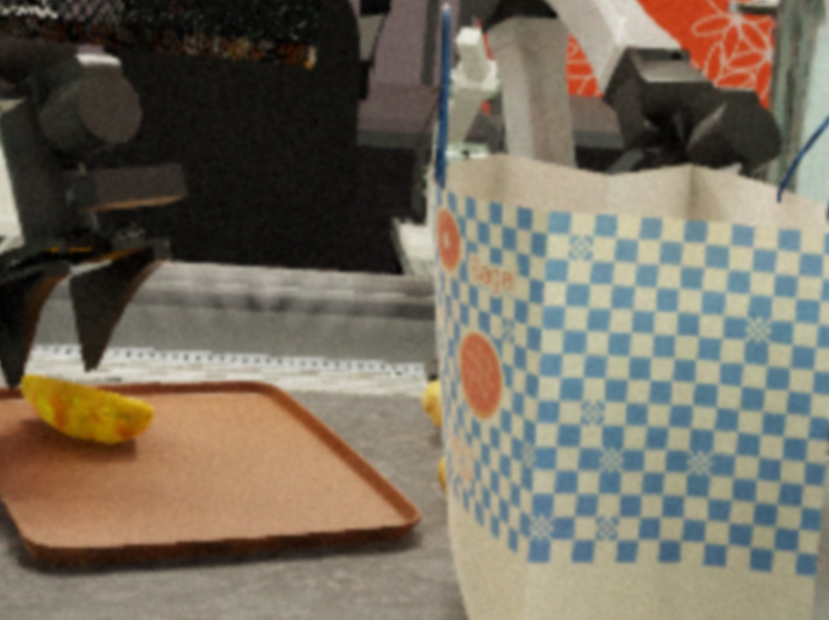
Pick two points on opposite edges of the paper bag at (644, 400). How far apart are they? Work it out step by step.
Physical size: about 20.8 cm
Edges: (439, 376), (828, 423)
Size in pixels = sqrt((828 - 439)^2 + (423 - 376)^2) = 392 px
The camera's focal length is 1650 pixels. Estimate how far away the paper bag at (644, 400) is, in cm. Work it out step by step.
Depth = focal length * physical size / size in pixels = 1650 * 20.8 / 392 = 87.6 cm
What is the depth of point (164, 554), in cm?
103.4
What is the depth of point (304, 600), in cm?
99.0
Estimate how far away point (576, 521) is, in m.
0.809
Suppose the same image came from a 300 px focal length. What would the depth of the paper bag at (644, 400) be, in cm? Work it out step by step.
Depth = focal length * physical size / size in pixels = 300 * 20.8 / 392 = 15.9 cm
